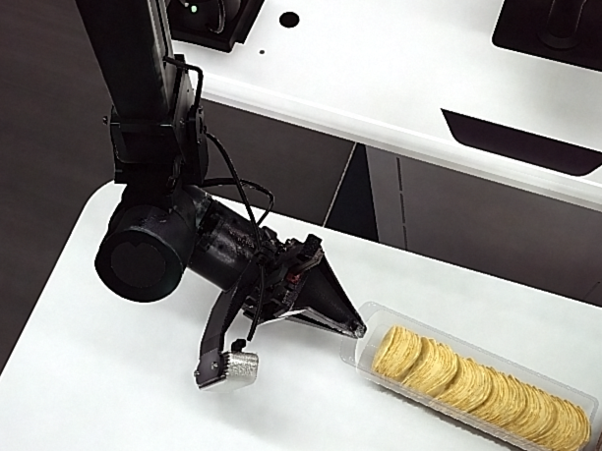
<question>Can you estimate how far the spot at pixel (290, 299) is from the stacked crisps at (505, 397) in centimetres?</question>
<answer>18</answer>
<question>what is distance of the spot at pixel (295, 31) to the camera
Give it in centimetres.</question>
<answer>91</answer>
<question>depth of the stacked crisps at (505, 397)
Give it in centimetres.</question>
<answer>78</answer>
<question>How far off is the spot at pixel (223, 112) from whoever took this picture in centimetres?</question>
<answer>178</answer>
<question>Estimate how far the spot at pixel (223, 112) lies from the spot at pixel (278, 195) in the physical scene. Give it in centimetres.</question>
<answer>20</answer>
